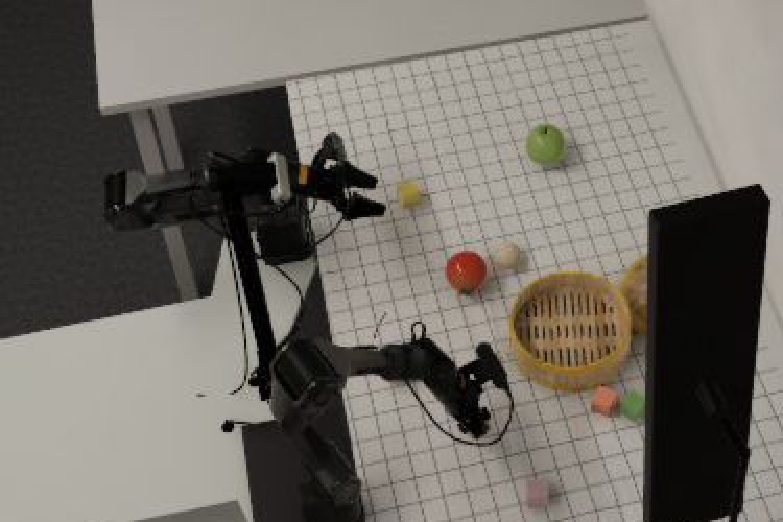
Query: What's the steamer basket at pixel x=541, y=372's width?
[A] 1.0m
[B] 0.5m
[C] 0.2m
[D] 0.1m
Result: [C] 0.2m
